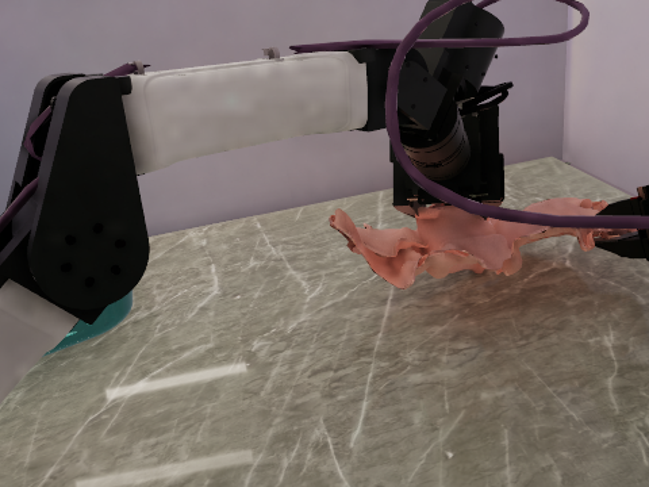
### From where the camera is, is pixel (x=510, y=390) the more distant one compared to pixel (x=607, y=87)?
no

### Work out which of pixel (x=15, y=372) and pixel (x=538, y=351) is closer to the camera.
pixel (x=15, y=372)

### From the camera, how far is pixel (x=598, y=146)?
0.959 meters

